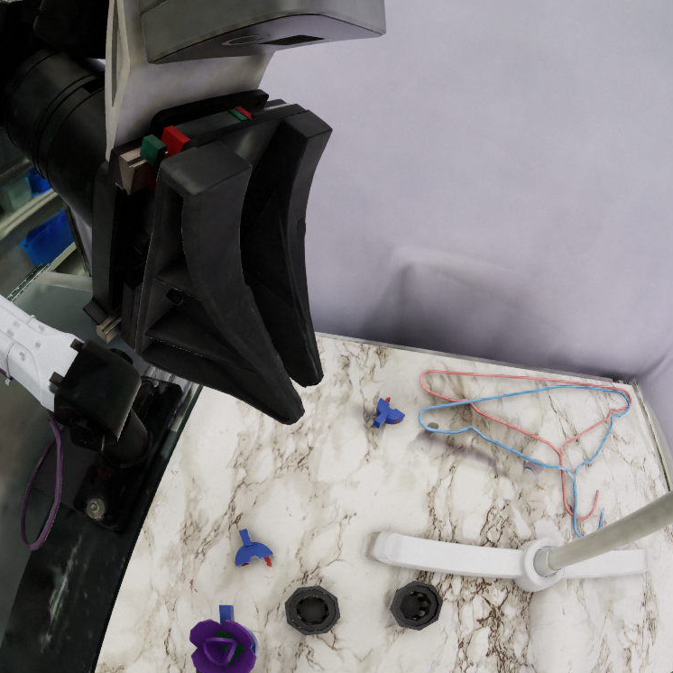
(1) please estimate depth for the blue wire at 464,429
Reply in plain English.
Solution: The range from the camera to the blue wire at 464,429 is 0.398 m.
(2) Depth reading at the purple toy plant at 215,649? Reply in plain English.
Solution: The purple toy plant at 215,649 lies at roughly 0.150 m from the camera.
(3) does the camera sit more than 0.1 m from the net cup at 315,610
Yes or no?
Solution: Yes.
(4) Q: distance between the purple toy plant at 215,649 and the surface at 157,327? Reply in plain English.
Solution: The distance of the purple toy plant at 215,649 from the surface at 157,327 is about 0.207 m.
